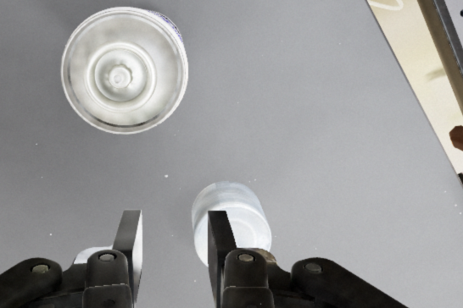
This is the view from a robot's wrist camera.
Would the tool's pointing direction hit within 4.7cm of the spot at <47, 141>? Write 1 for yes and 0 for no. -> 0
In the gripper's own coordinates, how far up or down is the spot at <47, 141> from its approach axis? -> It's 2.0cm down in the gripper's frame.
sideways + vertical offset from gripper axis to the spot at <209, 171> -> Shift 3.1cm to the right and 4.5cm down.
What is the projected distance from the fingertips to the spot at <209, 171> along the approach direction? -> 21.5cm more.
